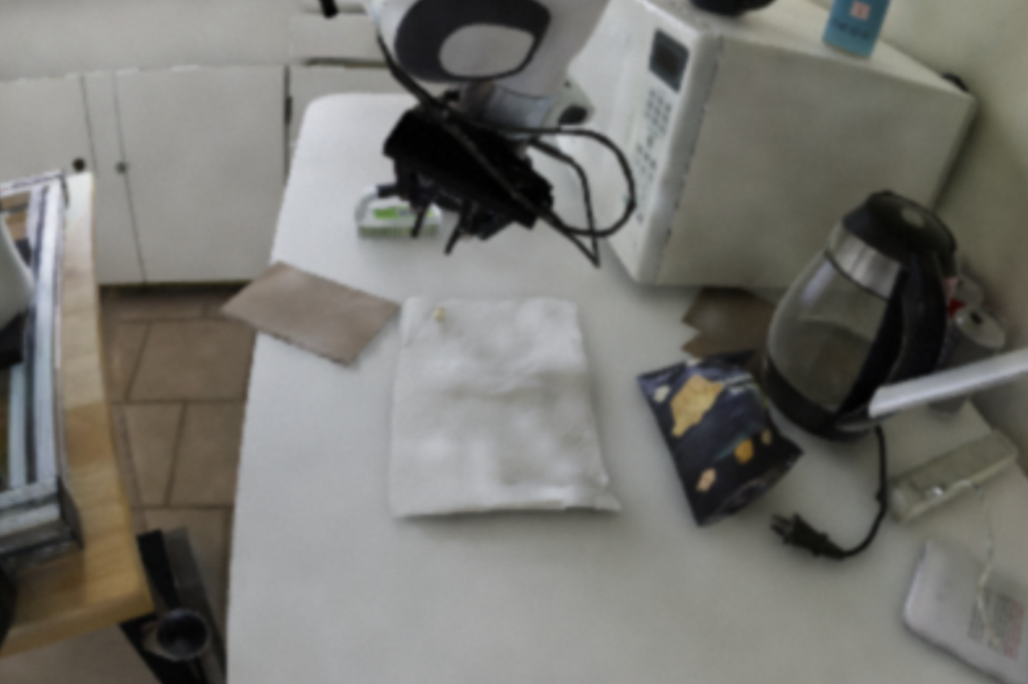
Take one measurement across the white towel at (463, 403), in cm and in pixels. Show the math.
Physical span ≈ 17.6 cm
Edges: (394, 406), (589, 399)
Span in the image = √((589 - 394)² + (406 - 399)²) = 195 px
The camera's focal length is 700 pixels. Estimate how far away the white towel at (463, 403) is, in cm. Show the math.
Depth = focal length · physical span / span in the image = 700 · 17.6 / 195 = 63.2 cm
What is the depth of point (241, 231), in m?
1.656
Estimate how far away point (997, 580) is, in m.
0.545
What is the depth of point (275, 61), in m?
1.414
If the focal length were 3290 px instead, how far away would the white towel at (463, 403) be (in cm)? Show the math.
Depth = focal length · physical span / span in the image = 3290 · 17.6 / 195 = 296.9 cm
